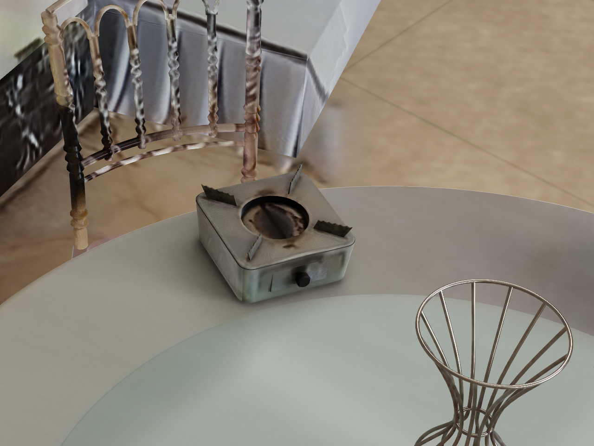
Prompt: Depth estimate for the surface at (420, 140), please.
Options: 1.72 meters | 1.16 meters | 2.56 meters | 3.81 meters
Response: 3.81 meters

Prompt: Need depth of the chair @ (130, 12) from the camera.
Options: 5.26 meters | 2.63 meters | 1.32 meters | 0.66 meters
Response: 2.63 meters

Prompt: The wire frame decoration @ (519, 388) or the grey stove @ (288, 244), which one's closer?
Options: the wire frame decoration | the grey stove
Response: the wire frame decoration

